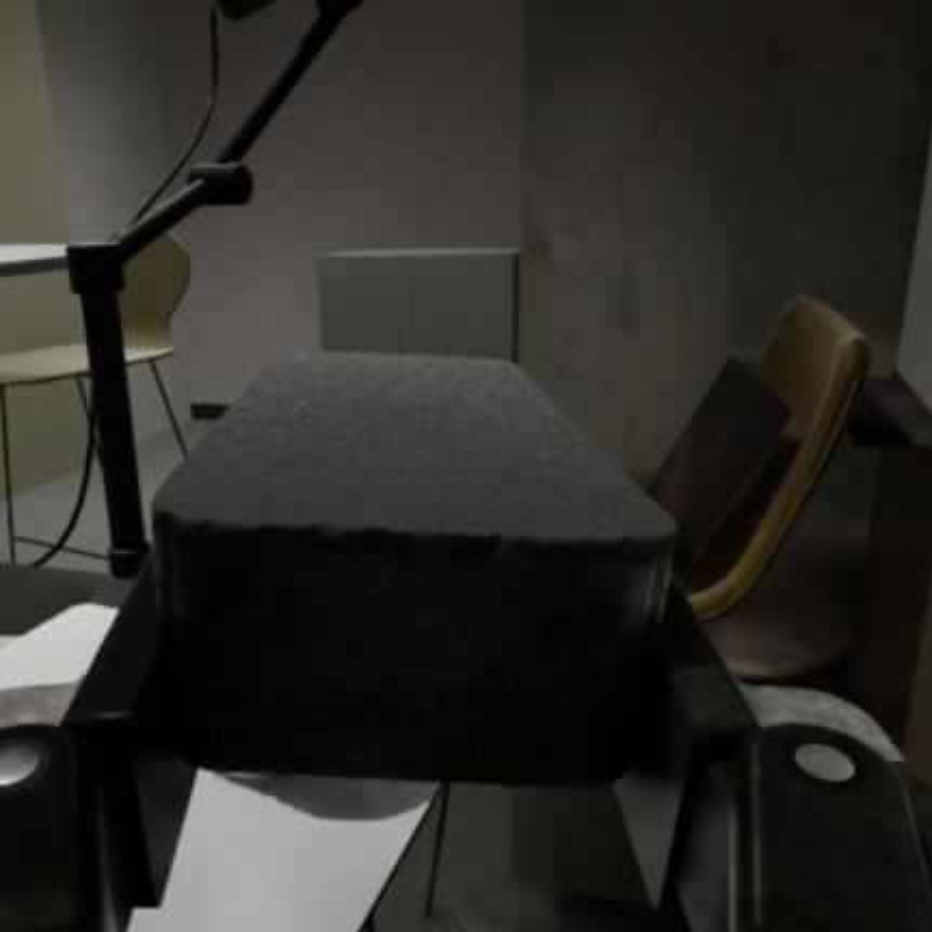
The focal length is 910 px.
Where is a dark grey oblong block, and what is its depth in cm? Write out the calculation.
Location: (293, 535)
Endpoints: (153, 556), (669, 580)
Apparent span = sqrt((669 - 153)**2 + (580 - 556)**2) = 517 px
Actual span ~ 4.9 cm
Distance from the camera = focal length * actual span / apparent span = 910 * 4.9 / 517 = 8.6 cm
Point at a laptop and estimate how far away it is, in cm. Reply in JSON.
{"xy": [738, 440], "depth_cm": 92.5}
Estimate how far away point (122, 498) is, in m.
0.575
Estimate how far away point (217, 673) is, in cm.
8.6
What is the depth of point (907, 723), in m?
0.887
